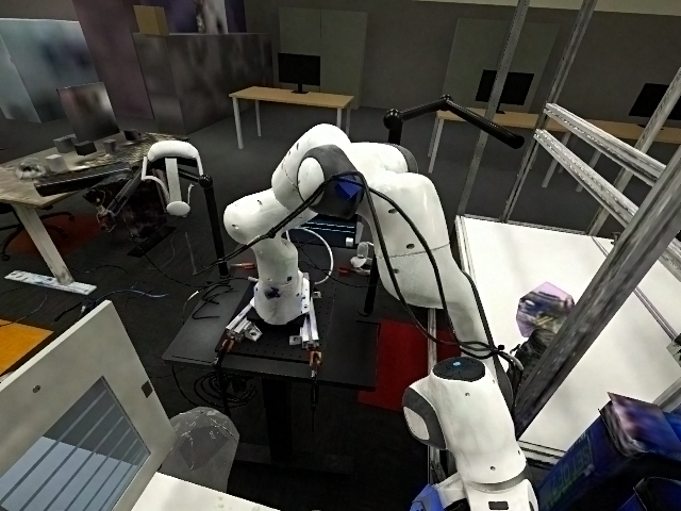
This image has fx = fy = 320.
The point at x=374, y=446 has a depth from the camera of 148.1 centimetres.
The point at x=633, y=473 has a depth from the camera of 57.7 centimetres.
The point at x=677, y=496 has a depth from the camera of 48.1 centimetres.
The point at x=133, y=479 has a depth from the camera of 47.9 centimetres.
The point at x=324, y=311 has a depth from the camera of 105.0 centimetres.
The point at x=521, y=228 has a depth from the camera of 170.7 centimetres.
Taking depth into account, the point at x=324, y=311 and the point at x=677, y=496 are 82.0 centimetres apart.
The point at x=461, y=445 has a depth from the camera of 39.9 centimetres.
